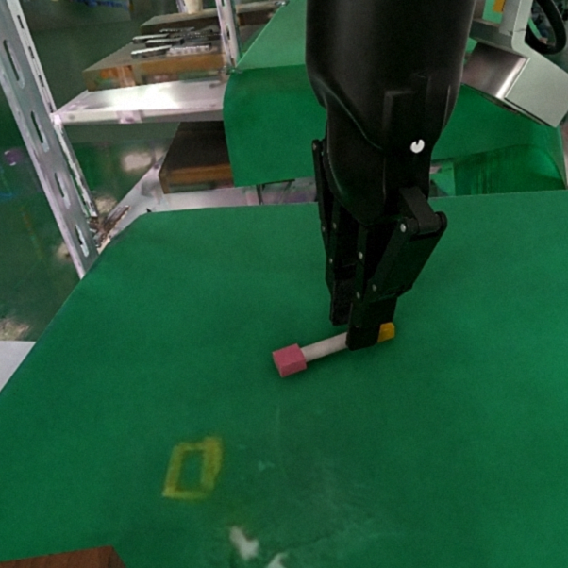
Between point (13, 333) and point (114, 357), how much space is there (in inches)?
67.68

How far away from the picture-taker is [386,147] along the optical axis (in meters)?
0.24

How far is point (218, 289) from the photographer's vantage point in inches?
17.07

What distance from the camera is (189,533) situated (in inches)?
10.69

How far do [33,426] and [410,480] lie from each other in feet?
0.78

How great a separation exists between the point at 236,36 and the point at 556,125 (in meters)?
1.19

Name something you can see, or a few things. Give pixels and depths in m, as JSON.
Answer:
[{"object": "toy", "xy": [292, 358], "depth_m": 0.347}]

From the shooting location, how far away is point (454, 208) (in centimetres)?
48.5

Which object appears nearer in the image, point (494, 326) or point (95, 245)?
point (494, 326)

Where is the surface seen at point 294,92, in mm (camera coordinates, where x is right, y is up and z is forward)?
(22, 389, 1082)

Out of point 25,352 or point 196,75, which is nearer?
point 25,352

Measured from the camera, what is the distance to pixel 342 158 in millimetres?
270

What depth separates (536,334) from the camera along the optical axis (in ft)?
1.15

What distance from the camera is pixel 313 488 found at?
0.28m

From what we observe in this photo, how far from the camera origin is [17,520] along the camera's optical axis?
11.39 inches

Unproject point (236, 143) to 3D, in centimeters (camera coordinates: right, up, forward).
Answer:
(-10.4, 30.4, 115.1)

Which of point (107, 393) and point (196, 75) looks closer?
point (107, 393)

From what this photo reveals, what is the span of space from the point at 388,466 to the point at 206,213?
330 millimetres
